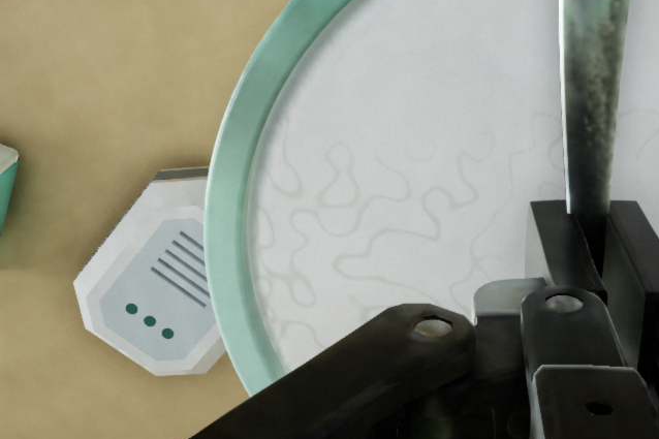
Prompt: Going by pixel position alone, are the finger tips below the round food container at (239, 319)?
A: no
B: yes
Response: A

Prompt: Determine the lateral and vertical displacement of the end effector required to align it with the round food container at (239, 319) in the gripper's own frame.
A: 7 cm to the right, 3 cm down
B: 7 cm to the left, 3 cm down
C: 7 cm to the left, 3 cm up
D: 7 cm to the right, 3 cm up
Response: B

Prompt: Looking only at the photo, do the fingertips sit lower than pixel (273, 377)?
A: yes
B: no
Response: B

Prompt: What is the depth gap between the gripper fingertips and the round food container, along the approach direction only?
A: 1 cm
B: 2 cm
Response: B

